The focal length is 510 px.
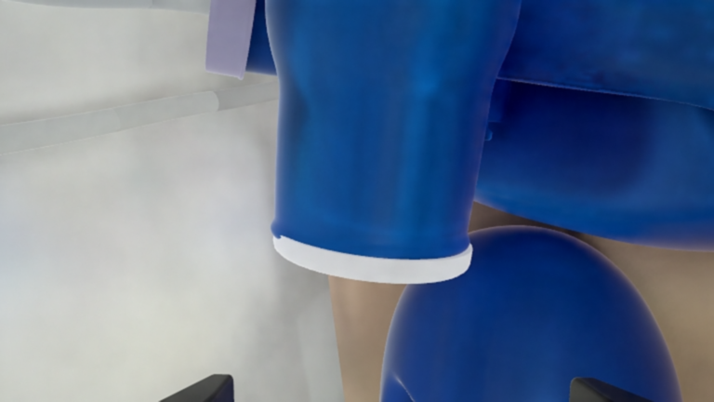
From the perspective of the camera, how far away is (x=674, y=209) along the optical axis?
17.3 cm

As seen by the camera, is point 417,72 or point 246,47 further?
point 246,47

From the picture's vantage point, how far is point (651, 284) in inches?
10.01

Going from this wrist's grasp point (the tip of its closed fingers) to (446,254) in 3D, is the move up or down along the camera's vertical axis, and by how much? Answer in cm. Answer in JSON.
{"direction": "up", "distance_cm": 2.8}

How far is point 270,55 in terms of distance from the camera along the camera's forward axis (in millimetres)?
197

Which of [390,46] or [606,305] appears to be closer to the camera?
[390,46]

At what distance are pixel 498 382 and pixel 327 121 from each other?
12.7 cm

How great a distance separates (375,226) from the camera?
0.407 feet

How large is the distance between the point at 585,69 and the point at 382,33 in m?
0.07

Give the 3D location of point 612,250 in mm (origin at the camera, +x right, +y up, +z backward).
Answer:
(132, -26, -262)

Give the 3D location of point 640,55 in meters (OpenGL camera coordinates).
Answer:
(0.078, 0.040, -0.139)

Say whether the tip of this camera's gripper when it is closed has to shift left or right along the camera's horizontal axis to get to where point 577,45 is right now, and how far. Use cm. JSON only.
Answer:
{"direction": "right", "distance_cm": 5.3}

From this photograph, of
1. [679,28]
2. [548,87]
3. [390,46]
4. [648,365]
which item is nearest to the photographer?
[390,46]

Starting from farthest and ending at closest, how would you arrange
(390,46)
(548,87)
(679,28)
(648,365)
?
(648,365)
(548,87)
(679,28)
(390,46)

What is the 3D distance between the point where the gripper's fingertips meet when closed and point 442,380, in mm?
104

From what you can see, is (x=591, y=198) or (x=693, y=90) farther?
(x=591, y=198)

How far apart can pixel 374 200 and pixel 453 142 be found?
0.02m

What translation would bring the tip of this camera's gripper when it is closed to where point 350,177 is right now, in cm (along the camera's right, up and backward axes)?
(-1.1, 4.7, -1.7)

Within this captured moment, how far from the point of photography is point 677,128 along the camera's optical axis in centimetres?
16.6

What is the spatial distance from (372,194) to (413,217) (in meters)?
0.01

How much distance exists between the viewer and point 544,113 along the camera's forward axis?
0.18 meters

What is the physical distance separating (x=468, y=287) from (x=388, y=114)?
0.408ft

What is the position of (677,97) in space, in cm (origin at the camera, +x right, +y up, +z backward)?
(8.9, 2.9, -14.2)

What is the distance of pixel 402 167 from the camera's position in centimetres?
12.1

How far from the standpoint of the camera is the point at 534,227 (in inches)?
9.91

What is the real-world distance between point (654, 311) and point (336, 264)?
0.20 meters

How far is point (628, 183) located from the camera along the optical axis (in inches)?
7.00
